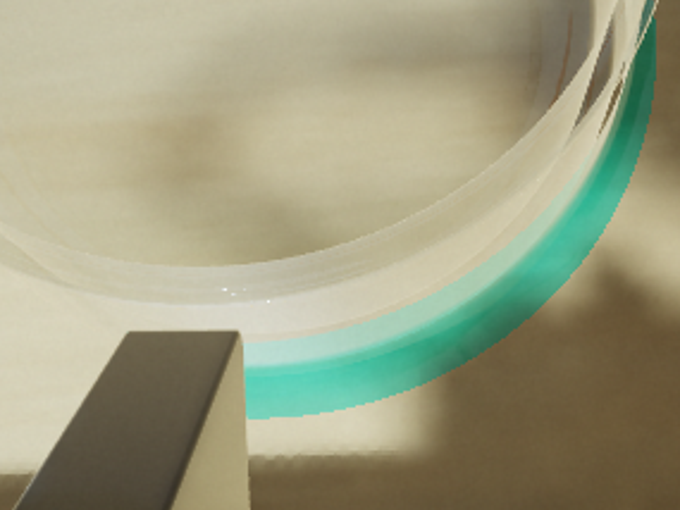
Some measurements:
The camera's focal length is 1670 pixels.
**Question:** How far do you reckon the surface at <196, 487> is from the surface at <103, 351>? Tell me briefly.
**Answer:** Somewhere around 9.5 in.

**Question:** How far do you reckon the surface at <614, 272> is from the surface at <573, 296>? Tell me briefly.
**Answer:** Somewhere around 0.4 in.

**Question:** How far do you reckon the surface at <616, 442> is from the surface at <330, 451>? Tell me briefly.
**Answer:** Somewhere around 2.1 in.

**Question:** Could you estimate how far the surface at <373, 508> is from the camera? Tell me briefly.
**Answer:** About 12.2 in.

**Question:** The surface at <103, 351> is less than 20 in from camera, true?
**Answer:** Yes.

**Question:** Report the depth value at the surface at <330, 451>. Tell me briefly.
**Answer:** About 12.3 in from the camera.

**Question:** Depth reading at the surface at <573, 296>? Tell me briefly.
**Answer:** 12.5 in, roughly.

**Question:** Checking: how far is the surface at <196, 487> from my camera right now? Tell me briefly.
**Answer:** It's 3.3 in away.

